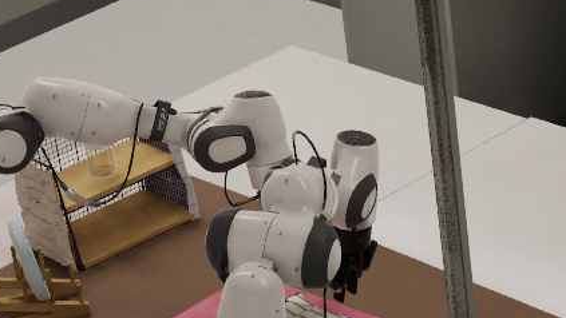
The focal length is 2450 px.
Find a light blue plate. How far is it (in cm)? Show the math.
Pixel: (42, 291)
Endpoints: (11, 219), (43, 300)
Size in the image = sqrt((43 - 11)^2 + (300 - 219)^2) = 87 px
Real size: about 17.3 cm
Distance from the camera = focal length * real size / size in the image = 2450 * 17.3 / 87 = 487.2 cm
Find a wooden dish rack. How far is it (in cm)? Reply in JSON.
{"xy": [63, 287], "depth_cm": 496.2}
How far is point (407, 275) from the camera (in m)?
4.85
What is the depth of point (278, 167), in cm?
418.0
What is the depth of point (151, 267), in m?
5.03
